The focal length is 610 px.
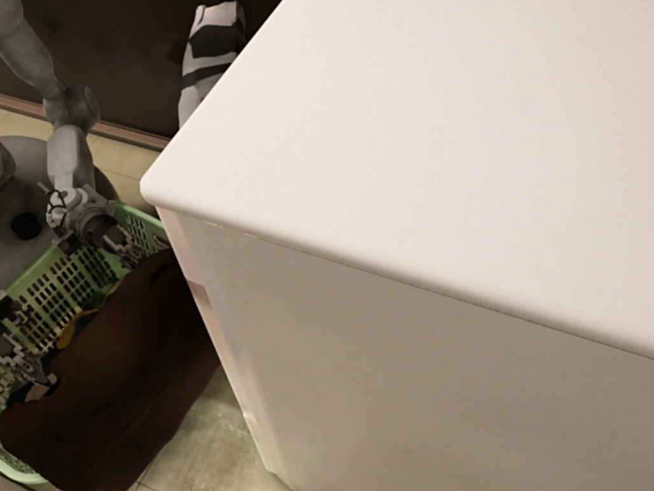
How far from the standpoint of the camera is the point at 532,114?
0.604m

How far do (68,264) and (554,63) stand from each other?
113.1 cm

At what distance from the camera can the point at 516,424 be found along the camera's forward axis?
2.095ft

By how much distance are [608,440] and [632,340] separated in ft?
0.577

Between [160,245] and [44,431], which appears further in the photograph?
[160,245]

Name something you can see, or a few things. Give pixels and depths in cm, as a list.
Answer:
- dark brown garment [94,424]: 100.3 cm

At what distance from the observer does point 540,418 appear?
23.91 inches

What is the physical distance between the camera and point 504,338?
1.717 ft

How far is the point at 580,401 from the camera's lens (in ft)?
1.812

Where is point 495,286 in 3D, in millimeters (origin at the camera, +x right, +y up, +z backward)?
(134, -32, -487)

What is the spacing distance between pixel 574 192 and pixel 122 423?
834 millimetres

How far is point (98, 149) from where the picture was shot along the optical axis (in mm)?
1972

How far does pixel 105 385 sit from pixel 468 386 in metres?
0.640

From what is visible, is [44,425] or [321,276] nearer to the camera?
[321,276]

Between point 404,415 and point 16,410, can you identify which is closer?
point 404,415

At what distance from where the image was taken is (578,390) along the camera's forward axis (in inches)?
21.24

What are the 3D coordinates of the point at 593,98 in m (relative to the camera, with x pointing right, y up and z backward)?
(0.268, 0.148, -0.613)

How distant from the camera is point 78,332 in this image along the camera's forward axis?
1.447m
